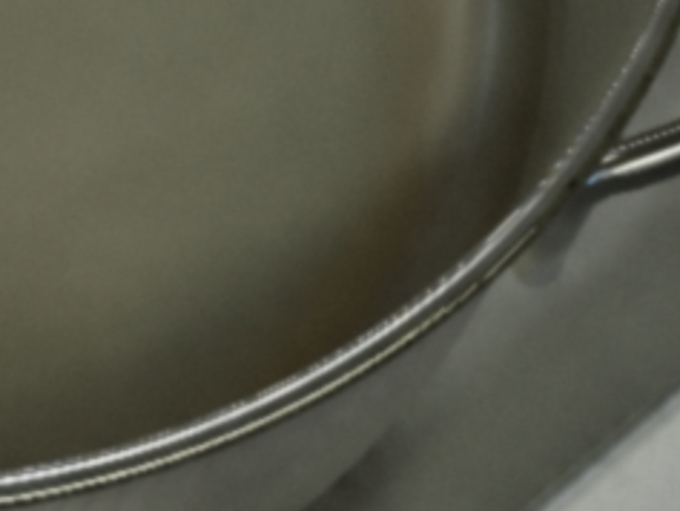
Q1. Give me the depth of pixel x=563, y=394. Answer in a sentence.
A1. The camera depth at pixel x=563, y=394 is 18.4 inches.

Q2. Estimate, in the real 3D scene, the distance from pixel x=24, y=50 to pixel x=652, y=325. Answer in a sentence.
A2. As the crow flies, pixel x=24, y=50 to pixel x=652, y=325 is 2.1 inches.

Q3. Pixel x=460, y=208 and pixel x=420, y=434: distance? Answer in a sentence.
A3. A string stretched from pixel x=460, y=208 to pixel x=420, y=434 would measure 0.7 inches.

